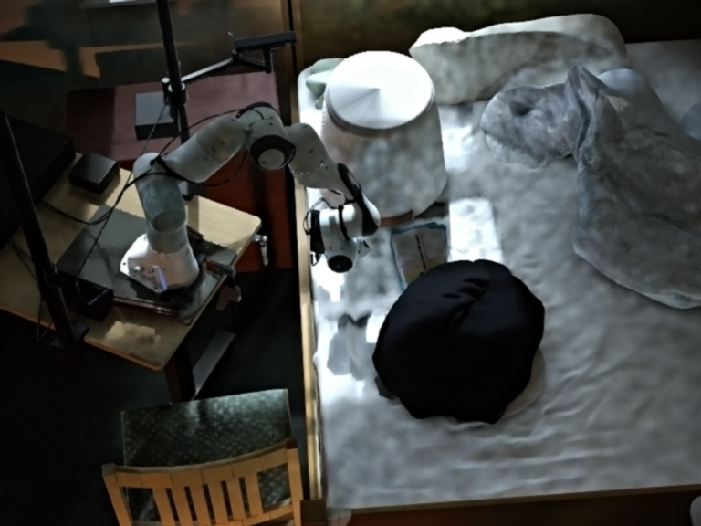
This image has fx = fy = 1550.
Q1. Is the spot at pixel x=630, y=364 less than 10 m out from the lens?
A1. yes

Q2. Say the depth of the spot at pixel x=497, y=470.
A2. The camera is 4.12 m from the spot at pixel x=497, y=470.

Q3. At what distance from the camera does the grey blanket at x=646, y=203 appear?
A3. 4.56 m, roughly.

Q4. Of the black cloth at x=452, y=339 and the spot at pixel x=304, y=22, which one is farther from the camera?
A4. The spot at pixel x=304, y=22, it's more distant.

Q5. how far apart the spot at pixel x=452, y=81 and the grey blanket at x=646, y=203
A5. ~0.81 m

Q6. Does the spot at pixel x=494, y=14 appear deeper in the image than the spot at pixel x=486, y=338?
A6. yes

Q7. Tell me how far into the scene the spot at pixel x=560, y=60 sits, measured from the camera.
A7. I'd estimate 5.00 m.

